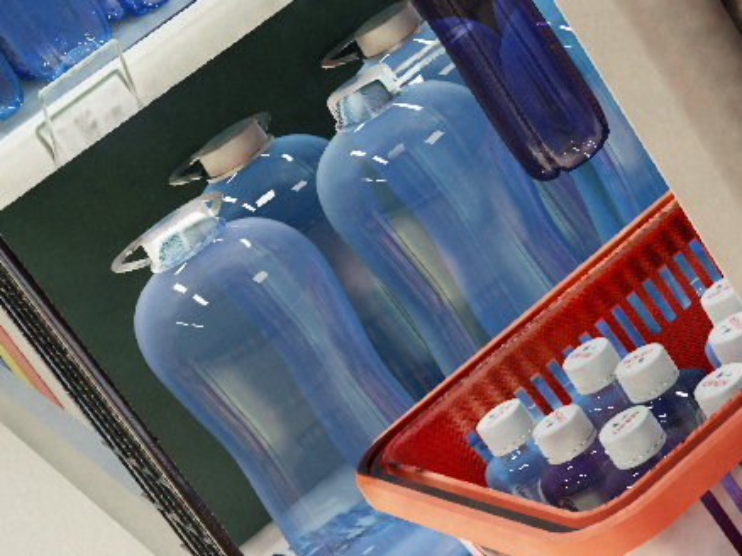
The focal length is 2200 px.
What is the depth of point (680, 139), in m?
0.779
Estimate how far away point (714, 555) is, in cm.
110.1
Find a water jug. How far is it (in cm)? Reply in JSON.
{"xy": [234, 363], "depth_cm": 135.7}
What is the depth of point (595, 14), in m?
0.768
